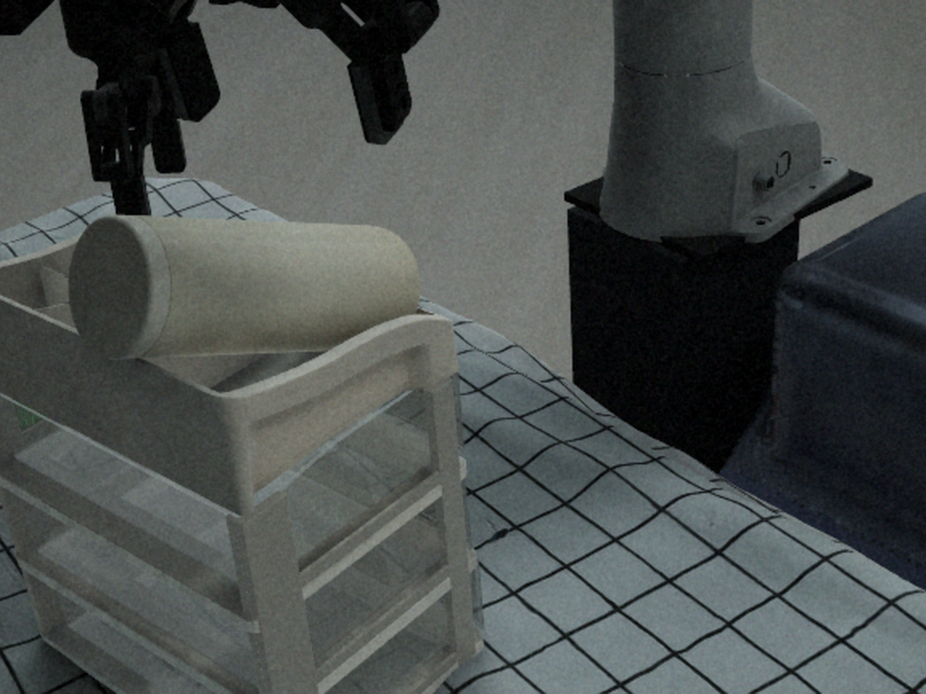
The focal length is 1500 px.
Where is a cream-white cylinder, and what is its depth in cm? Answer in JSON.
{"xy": [249, 277], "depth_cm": 66.5}
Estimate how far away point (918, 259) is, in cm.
111.7
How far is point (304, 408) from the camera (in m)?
0.683
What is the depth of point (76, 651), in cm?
86.5
